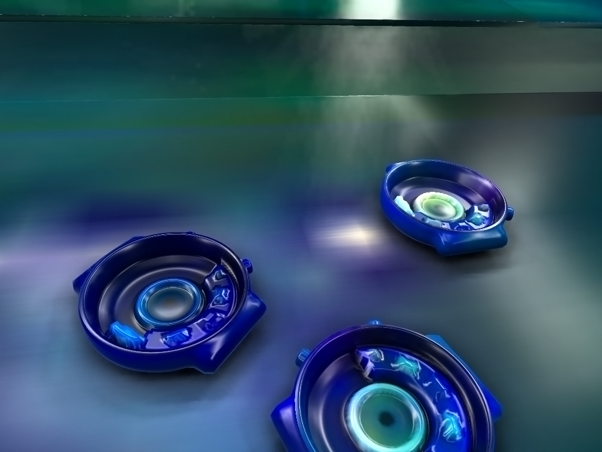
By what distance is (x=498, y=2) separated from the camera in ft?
1.383

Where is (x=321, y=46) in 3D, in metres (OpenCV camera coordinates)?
(0.014, -0.120, 0.316)

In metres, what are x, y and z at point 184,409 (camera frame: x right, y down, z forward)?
(-0.028, 0.044, 0.112)

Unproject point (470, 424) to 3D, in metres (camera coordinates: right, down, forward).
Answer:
(0.039, 0.046, 0.109)

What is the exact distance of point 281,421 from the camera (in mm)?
102

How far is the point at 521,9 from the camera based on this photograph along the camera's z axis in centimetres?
40.9

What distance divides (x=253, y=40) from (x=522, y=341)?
10.16 inches

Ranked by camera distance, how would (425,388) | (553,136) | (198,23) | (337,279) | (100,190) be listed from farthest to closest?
(198,23)
(553,136)
(100,190)
(337,279)
(425,388)

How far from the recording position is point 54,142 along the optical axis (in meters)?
0.197

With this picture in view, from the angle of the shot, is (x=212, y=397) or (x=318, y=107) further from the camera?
(x=318, y=107)

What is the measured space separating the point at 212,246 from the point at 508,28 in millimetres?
345

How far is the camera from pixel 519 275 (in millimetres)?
155

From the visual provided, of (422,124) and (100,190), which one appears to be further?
(422,124)

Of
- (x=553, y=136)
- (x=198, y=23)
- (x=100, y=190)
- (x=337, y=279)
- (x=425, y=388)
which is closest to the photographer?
(x=425, y=388)

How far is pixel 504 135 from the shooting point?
229 millimetres

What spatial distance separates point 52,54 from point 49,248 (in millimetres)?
178

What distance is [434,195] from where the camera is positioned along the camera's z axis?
179 millimetres

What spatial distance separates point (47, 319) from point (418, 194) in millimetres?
132

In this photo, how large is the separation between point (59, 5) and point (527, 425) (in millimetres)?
376

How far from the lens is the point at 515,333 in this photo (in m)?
0.136

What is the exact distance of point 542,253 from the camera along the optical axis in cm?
16.4
